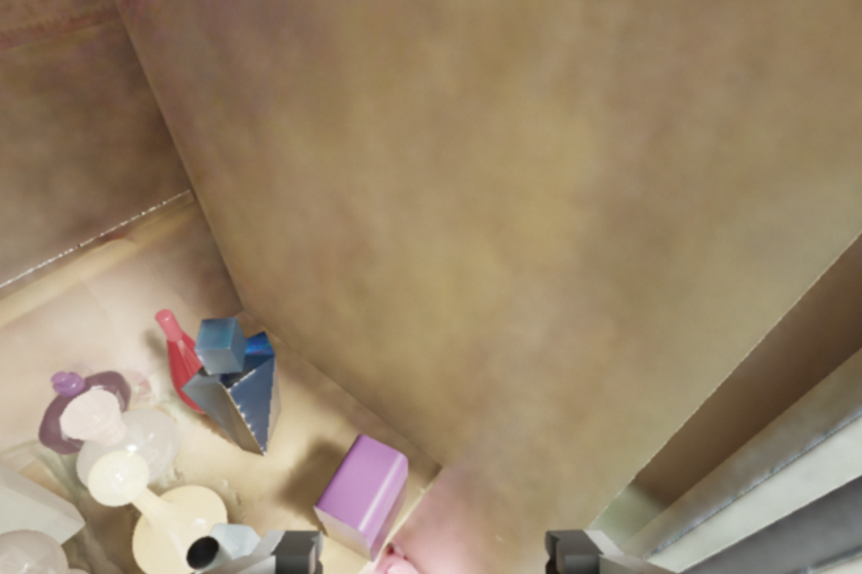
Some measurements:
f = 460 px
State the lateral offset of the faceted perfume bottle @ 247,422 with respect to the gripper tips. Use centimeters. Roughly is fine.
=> 15 cm to the left
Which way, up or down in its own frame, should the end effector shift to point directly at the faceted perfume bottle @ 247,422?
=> down
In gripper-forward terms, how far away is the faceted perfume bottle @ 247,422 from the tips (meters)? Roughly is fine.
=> 0.27 m
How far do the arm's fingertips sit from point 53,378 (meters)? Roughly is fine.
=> 0.44 m
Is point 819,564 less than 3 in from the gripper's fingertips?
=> no
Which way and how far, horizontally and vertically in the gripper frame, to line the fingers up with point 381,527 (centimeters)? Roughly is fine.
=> 3 cm to the left, then 9 cm down
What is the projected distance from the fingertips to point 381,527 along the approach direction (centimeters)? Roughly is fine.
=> 24 cm
